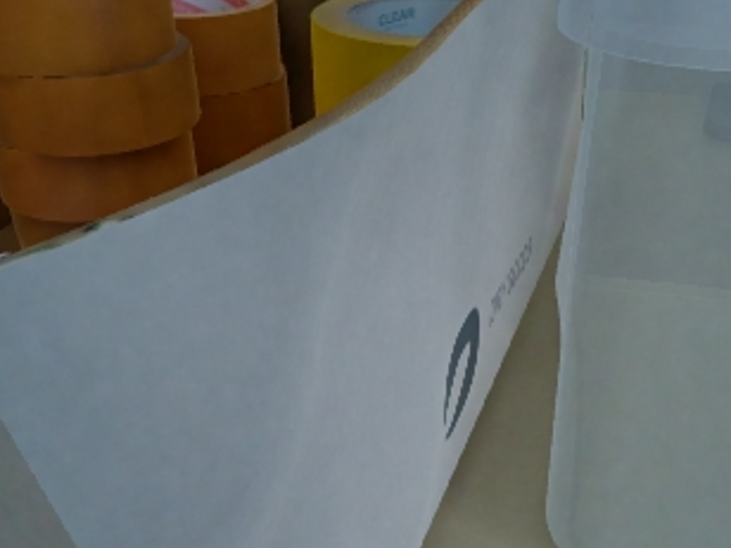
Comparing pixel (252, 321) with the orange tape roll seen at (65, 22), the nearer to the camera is pixel (252, 321).
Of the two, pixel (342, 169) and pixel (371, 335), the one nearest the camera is pixel (342, 169).
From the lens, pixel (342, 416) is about 19.0 centimetres away.
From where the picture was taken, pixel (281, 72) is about 52.5 centimetres away.
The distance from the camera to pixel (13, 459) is 10.8 centimetres.
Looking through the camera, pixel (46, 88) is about 37.2 centimetres away.
